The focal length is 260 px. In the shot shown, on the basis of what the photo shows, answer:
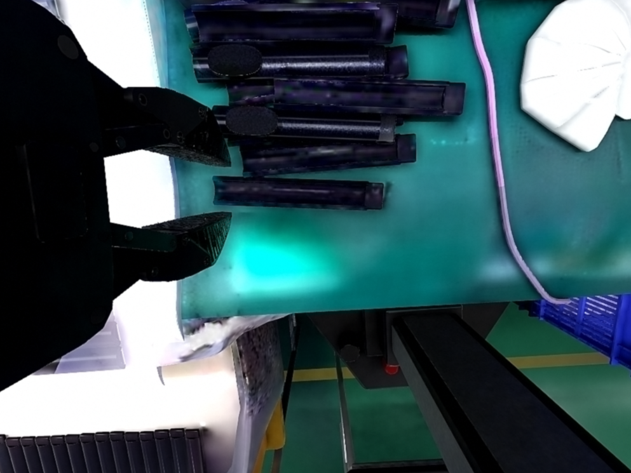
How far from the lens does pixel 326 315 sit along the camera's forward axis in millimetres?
715

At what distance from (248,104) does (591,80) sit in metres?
0.238

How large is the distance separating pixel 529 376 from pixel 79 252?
4.770 feet

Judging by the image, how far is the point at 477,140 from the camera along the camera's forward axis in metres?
0.200

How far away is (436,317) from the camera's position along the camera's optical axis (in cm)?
57.7

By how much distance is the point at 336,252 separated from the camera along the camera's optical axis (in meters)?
0.217

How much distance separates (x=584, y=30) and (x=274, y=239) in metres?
0.257

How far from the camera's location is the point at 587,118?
18.4 cm

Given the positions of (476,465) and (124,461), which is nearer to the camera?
(476,465)

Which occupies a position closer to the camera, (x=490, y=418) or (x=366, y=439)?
(x=490, y=418)

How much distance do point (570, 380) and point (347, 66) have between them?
1.499 meters

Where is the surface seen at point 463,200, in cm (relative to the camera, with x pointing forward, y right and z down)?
(20.8, 11.7, -2.8)

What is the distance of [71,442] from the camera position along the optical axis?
0.410 meters

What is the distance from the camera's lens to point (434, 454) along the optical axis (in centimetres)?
112.0

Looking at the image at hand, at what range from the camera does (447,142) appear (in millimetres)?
201

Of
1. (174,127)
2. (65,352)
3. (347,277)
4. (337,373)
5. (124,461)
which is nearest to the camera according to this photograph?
(65,352)

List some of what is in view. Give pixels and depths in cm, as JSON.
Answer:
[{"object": "long dark bar", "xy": [273, 161], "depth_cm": 19.9}, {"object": "pale cable", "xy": [541, 290], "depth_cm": 21.5}]

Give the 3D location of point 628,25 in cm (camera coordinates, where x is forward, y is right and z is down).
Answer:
(17.1, 20.3, -13.8)
